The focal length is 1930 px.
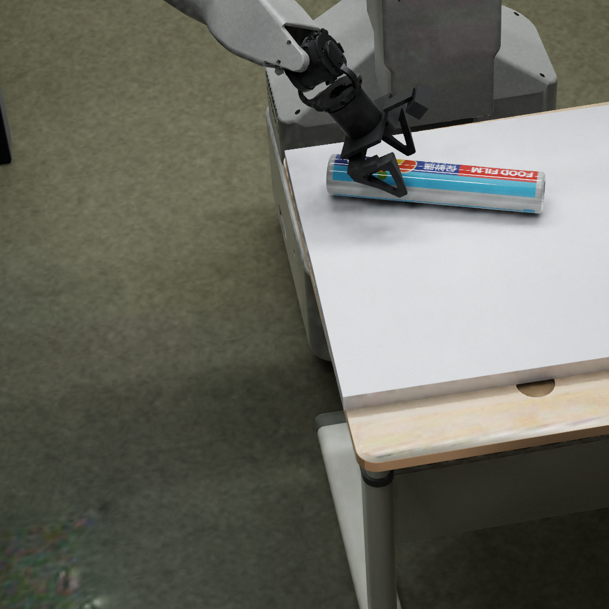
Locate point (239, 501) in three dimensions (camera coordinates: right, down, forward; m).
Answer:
(-0.106, 0.319, 3.122)

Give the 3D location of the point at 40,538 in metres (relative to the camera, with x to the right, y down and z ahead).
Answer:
(-0.424, 0.375, 3.089)

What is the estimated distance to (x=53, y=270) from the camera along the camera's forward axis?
3.54 m

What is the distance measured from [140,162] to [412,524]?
1.28 m

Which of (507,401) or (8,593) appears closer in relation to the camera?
(507,401)

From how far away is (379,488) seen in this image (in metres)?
2.64

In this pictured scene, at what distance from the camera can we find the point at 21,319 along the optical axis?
345.3 cm

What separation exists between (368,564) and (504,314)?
473 mm

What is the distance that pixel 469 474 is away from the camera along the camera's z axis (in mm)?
2667

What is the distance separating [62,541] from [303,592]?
40.4cm

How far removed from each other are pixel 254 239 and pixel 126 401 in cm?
45.3

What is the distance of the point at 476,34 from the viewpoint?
2953mm

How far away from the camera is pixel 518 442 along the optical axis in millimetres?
2411

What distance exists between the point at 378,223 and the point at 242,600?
0.68 metres

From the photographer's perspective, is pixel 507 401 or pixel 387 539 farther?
pixel 387 539

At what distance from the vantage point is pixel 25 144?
3810mm

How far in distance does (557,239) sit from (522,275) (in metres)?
0.09

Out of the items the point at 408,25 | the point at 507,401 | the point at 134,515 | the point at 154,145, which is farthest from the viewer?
the point at 154,145

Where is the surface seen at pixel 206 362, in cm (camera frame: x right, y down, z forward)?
(-17.0, 10.1, 335.1)

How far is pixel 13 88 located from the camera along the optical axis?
155.22 inches

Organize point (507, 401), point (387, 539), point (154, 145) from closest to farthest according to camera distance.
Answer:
point (507, 401) → point (387, 539) → point (154, 145)

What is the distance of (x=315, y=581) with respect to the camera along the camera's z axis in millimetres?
2998

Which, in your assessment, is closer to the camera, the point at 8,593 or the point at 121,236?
the point at 8,593
